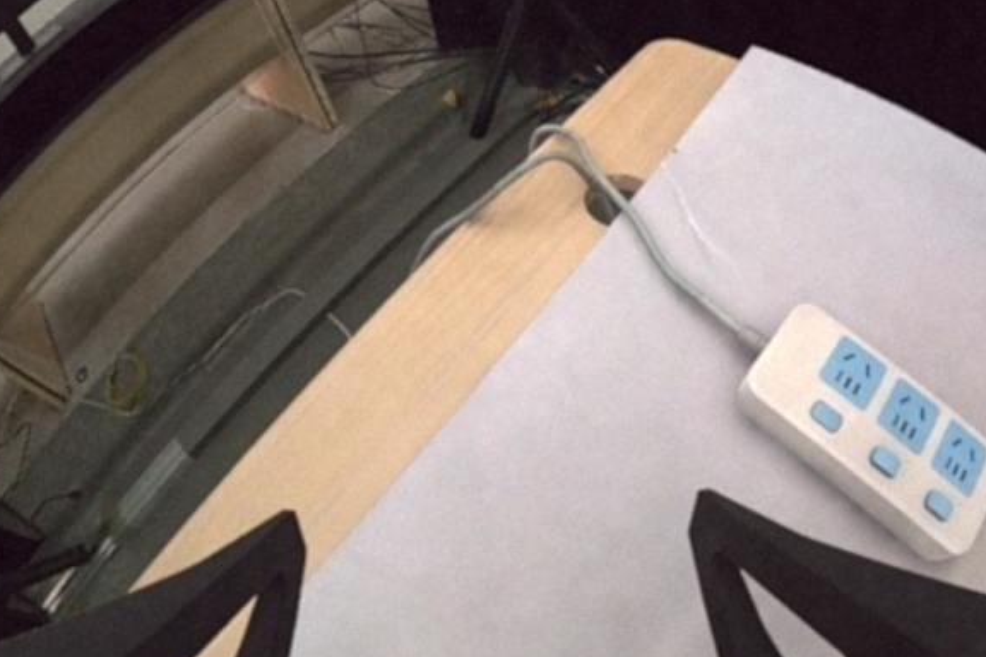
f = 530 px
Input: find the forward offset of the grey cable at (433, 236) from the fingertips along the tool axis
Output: 34.2 cm
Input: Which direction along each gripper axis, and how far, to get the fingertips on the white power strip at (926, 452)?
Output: Right by 23.1 cm, then down by 6.5 cm, then forward by 8.0 cm
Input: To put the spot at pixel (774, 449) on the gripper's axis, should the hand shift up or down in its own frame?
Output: Down
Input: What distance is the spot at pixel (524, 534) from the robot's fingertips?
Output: 17.3 cm
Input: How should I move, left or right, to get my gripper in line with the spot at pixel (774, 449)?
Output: Right
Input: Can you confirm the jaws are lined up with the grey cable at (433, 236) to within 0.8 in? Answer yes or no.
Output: No
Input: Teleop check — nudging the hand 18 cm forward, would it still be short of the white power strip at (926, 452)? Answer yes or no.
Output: No
